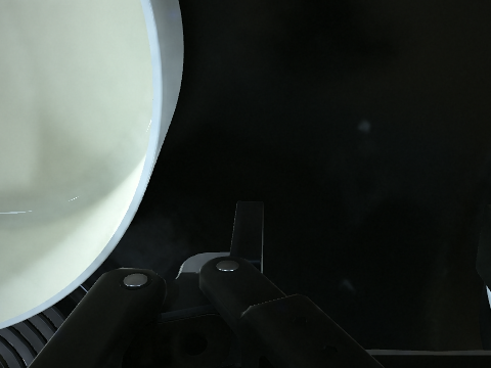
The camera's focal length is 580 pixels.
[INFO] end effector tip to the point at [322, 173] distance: 0.18 m.
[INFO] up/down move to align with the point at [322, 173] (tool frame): Down by 0.04 m.
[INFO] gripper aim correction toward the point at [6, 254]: Left by 0.17 m; down by 0.07 m.
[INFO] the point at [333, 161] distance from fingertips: 0.18 m.
